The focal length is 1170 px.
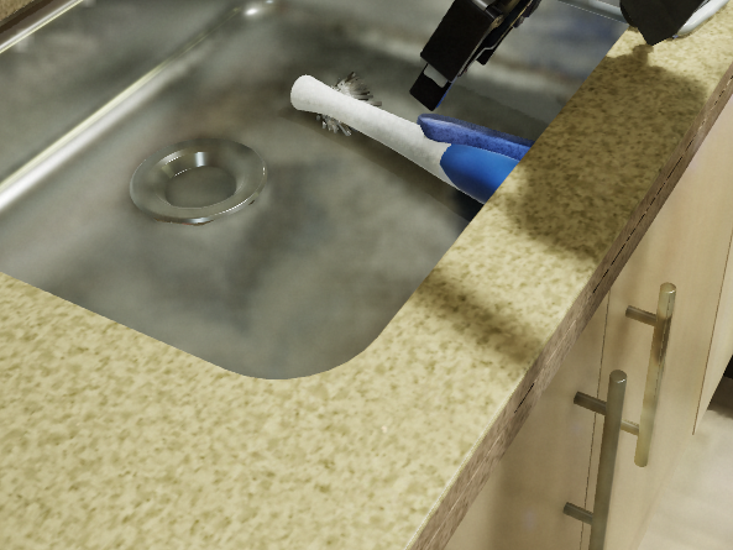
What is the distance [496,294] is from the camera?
0.627 m

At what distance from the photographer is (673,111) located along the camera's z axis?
745 mm

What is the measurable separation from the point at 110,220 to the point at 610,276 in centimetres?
43.7

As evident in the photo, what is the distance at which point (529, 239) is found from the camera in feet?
2.163

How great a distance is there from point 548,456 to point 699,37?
314 millimetres

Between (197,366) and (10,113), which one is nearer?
(197,366)

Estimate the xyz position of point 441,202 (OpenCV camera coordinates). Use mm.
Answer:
(60, -58, 933)

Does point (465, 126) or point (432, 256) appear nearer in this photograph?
point (432, 256)

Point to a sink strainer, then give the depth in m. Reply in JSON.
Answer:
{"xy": [186, 188], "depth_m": 0.982}

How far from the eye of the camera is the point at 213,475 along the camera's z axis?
0.549 m

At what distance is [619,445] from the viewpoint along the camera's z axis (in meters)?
1.050

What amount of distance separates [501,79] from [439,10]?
0.088 meters

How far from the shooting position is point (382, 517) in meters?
0.526

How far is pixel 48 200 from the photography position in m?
0.958

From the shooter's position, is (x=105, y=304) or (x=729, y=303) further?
(x=729, y=303)

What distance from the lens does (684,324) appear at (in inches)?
45.46

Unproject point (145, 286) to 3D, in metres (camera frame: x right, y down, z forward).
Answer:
(-0.164, 0.008, 0.879)

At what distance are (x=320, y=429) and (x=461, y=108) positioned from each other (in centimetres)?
52.5
